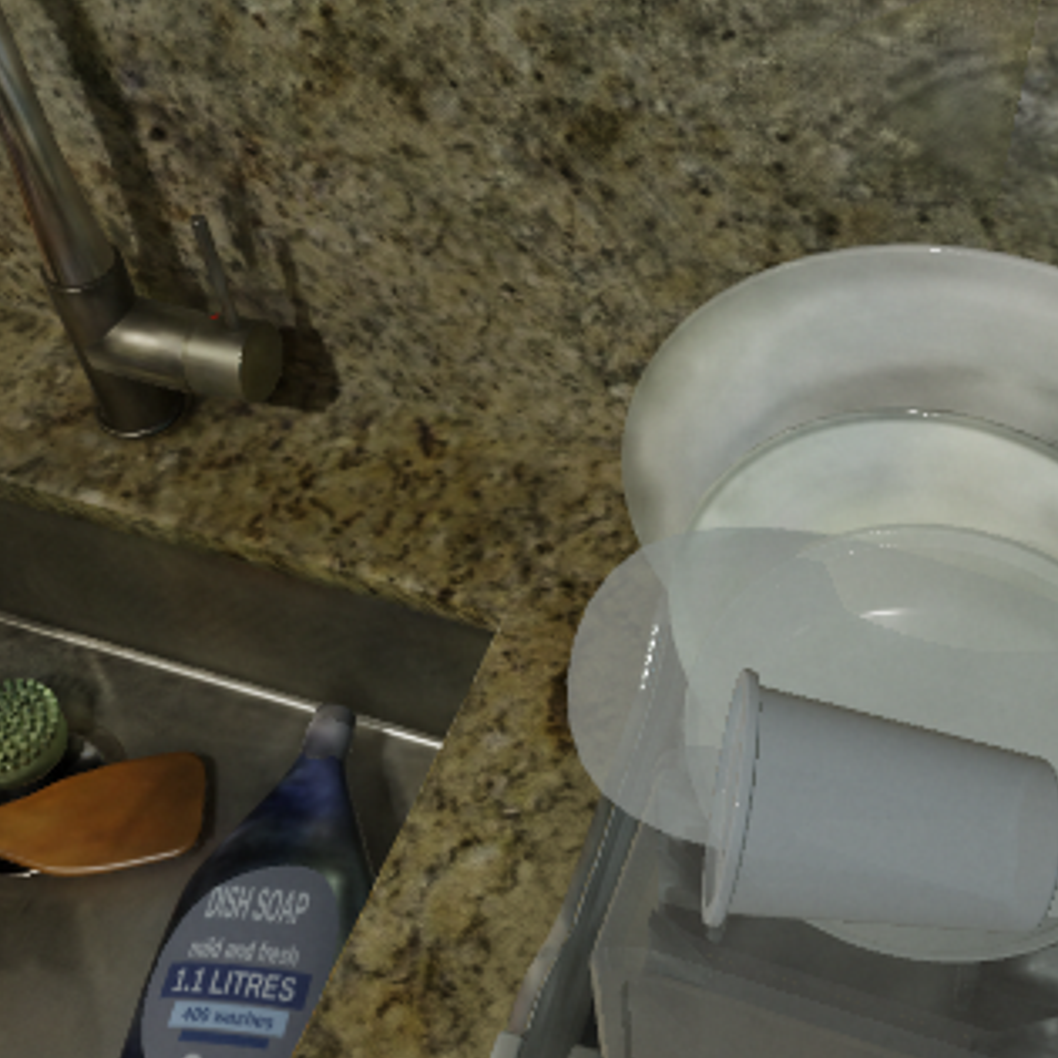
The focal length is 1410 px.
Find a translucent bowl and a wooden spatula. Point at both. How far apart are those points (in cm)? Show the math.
Translucent bowl: pixel (1052, 609), depth ≈ 49.1 cm
Wooden spatula: pixel (152, 824), depth ≈ 82.2 cm
Difference in the image plane ≈ 45.6 cm
Depth difference = 82.2 − 49.1 = 33.1 cm
Straight-line distance = √(difference in the image plane² + depth difference²) = √(45.6² + 33.1²) = 56.3 cm
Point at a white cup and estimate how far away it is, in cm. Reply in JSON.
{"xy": [834, 844], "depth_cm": 38.8}
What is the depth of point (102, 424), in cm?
81.7
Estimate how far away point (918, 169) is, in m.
0.601
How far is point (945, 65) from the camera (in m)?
0.561
